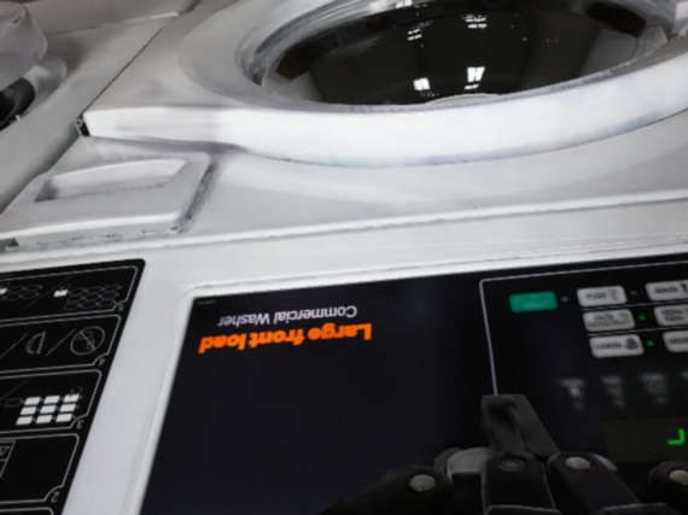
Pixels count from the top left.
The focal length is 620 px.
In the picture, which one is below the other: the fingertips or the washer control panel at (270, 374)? the fingertips
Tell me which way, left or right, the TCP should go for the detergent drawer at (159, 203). left
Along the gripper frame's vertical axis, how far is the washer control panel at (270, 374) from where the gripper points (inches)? 1.4 down
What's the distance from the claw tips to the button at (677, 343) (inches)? 6.5
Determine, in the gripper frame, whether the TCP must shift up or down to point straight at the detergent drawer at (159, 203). up
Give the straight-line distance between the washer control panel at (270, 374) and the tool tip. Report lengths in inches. 6.8
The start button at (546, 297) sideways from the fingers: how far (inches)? 2.0 to the right
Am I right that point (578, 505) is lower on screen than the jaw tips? yes
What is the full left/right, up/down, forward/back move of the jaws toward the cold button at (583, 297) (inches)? 2.7 to the right / 0.1 up / 6.1 forward
